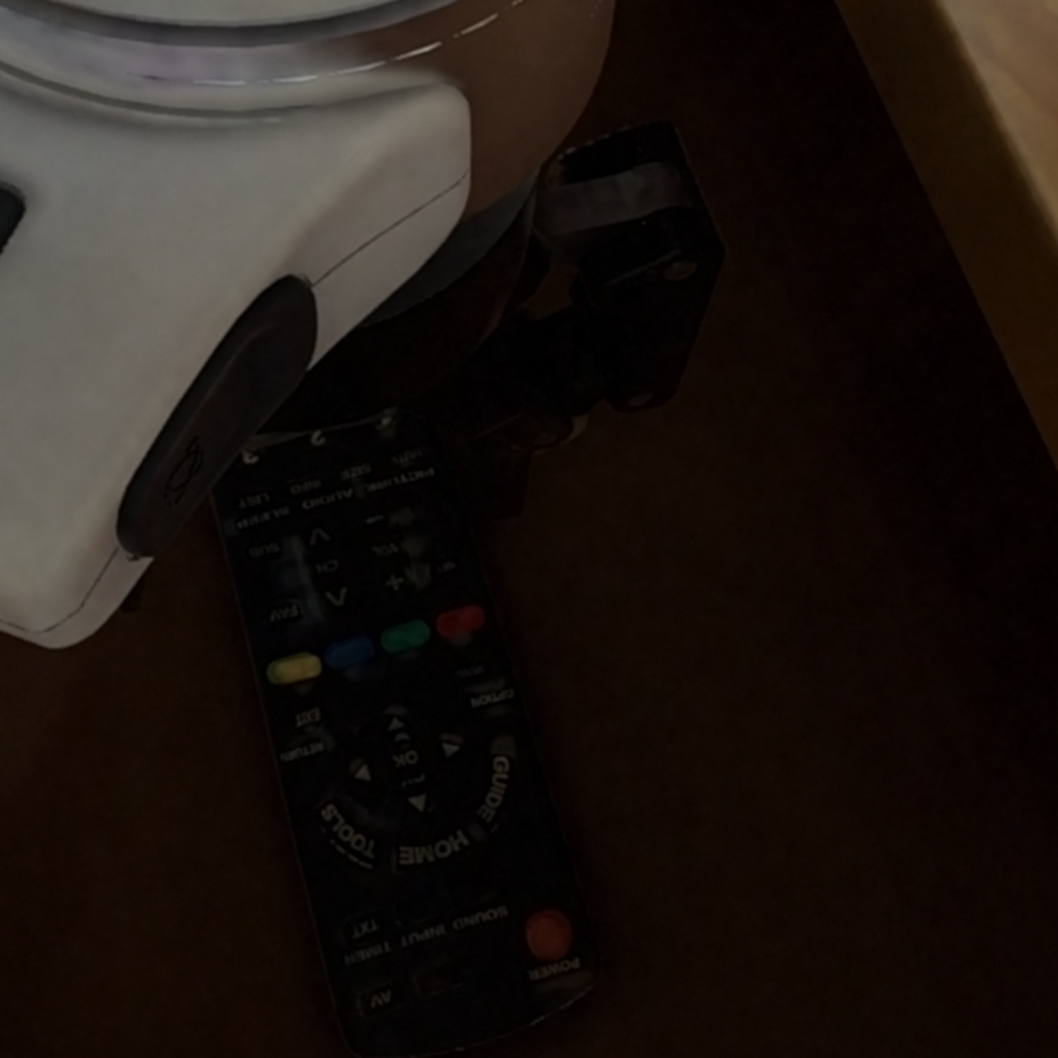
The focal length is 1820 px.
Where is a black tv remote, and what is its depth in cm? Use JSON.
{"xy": [477, 936], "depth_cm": 33.7}
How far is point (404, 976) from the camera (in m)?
0.334
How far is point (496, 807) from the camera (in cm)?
34.8
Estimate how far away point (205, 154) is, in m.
0.174
